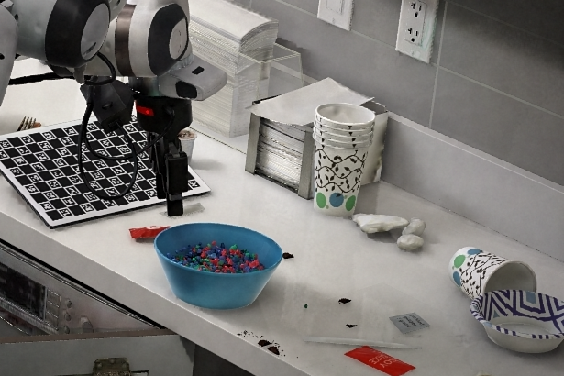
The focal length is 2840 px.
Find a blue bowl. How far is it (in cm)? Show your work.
Pixel: (234, 286)
Edges: (161, 266), (277, 266)
Apparent size = 277 - 161 = 116 px
True size ≈ 15.6 cm
Depth = focal length * true size / apparent size = 2840 * 15.6 / 116 = 381.9 cm
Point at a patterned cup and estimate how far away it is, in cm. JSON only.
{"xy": [462, 270], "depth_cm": 390.6}
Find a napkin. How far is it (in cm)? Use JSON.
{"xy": [304, 102], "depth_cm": 426.6}
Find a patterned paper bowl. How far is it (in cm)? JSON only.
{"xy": [517, 328], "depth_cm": 384.8}
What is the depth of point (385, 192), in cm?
427.3
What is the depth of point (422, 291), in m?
3.94
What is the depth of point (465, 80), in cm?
417.8
